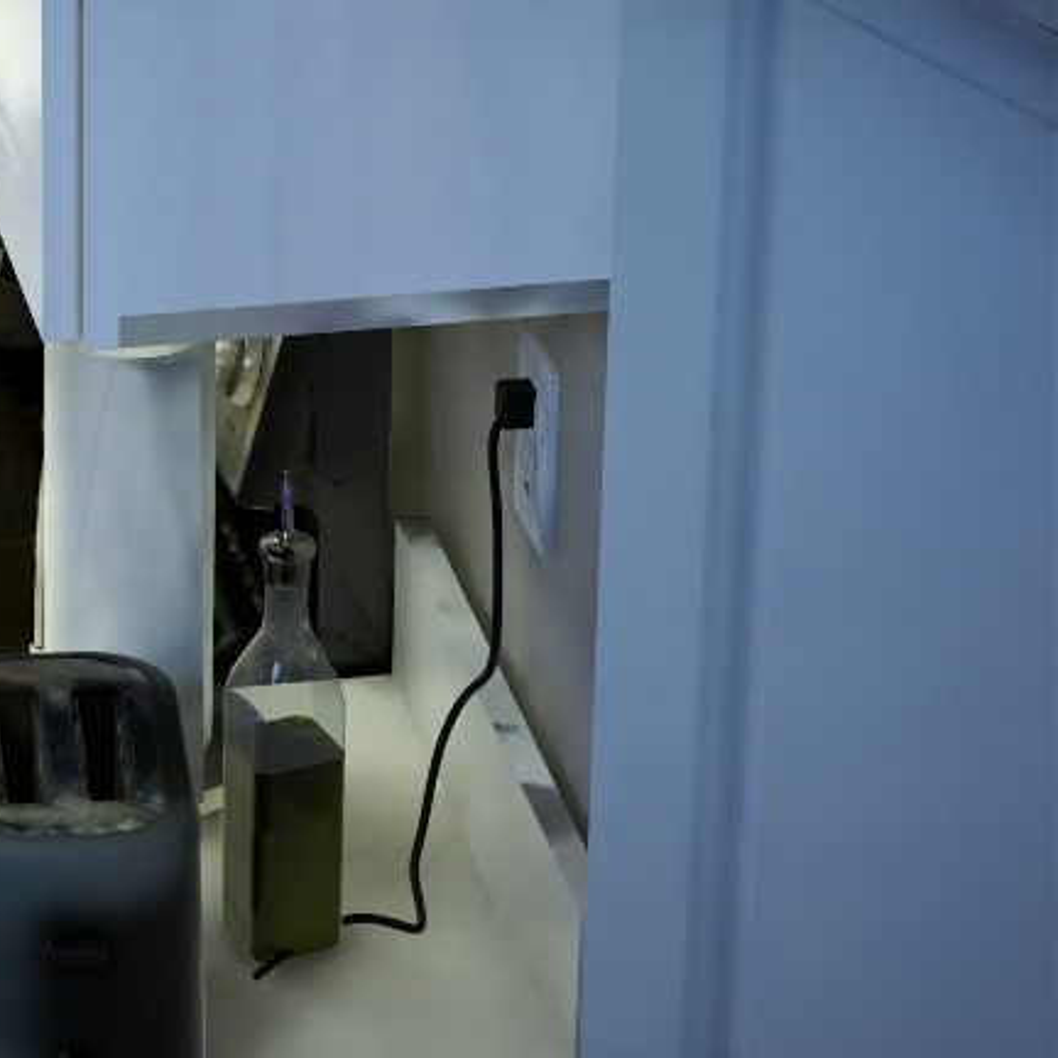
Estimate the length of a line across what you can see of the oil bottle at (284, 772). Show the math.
True span ≈ 7.2 cm
Edge pixels: (223, 771), (344, 773)
Span in pixels = √((344 - 223)² + (773 - 771)²) = 121 px
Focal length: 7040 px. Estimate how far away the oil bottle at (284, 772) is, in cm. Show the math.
Distance from the camera = focal length · true span / span in pixels = 7040 · 7.2 / 121 = 418.9 cm
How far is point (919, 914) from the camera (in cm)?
299.4
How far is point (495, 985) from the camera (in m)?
4.052
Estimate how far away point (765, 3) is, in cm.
292.5
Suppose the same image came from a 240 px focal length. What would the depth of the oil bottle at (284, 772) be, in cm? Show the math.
Distance from the camera = focal length · true span / span in pixels = 240 · 7.2 / 121 = 14.3 cm
